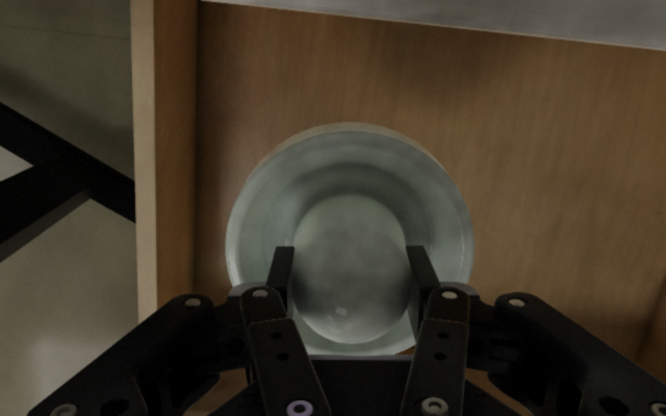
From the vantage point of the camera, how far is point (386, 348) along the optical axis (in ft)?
0.720

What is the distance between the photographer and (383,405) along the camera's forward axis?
11.0cm

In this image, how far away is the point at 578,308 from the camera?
41.8 centimetres

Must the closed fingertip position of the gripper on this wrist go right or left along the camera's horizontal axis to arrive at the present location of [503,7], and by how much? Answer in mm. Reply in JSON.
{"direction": "right", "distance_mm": 55}

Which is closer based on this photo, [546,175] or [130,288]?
[546,175]

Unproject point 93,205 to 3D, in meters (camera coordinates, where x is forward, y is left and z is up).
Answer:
(1.122, 0.517, 0.006)

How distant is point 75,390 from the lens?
0.112 meters

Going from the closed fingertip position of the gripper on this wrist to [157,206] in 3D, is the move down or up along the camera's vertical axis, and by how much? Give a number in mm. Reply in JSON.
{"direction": "up", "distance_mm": 24}

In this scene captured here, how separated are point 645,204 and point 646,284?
2.70 inches

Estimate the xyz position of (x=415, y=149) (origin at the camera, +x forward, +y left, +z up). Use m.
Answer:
(0.194, -0.031, 0.022)

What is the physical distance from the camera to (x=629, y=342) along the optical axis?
429mm

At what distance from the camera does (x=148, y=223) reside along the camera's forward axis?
294mm

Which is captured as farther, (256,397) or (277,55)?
(277,55)

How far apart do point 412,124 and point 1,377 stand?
132.9cm

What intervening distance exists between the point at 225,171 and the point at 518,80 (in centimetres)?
21.6

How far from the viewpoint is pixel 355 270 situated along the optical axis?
164 millimetres

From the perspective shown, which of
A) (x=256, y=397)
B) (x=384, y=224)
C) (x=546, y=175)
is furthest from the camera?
(x=546, y=175)

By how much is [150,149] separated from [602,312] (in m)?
0.364

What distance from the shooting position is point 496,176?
381 millimetres

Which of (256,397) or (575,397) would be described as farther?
(575,397)

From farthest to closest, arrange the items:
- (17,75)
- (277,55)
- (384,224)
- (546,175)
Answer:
(17,75) > (546,175) > (277,55) > (384,224)

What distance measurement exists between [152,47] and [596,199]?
323 millimetres

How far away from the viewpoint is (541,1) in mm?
188

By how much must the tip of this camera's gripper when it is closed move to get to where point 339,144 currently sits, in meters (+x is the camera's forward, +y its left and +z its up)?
(-0.009, 0.004, 0.047)

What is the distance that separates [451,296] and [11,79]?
1145 millimetres

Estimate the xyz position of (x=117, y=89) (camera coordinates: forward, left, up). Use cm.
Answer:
(104.3, 43.3, 23.7)

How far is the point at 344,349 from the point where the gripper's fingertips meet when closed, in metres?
0.041
